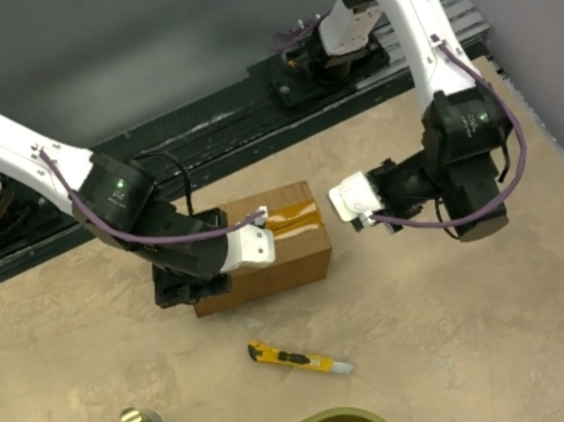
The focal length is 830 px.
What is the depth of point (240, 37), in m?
1.449
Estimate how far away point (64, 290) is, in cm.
129.2
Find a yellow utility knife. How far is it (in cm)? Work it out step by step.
Pixel: (283, 358)
Edges: (248, 349), (349, 372)
Apparent size = sqrt((349 - 248)**2 + (372 - 349)**2) = 104 px
Physical size ~ 15.1 cm
Distance = focal length * physical size / apparent size = 830 * 15.1 / 104 = 120.5 cm
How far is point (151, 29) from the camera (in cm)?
146.7
